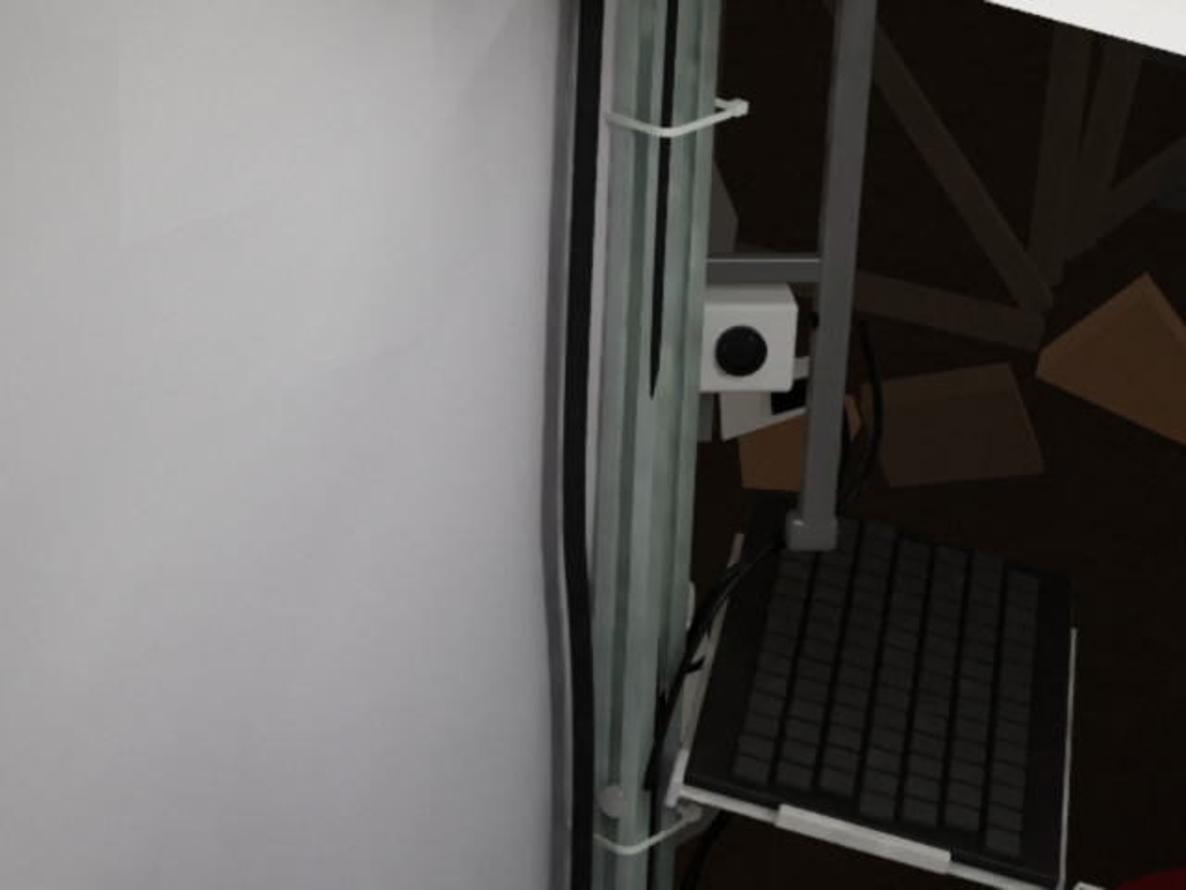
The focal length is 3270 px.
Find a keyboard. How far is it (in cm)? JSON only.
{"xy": [832, 664], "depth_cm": 153.7}
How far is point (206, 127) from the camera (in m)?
1.151
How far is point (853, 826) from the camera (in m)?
1.419
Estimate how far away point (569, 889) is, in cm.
145.6
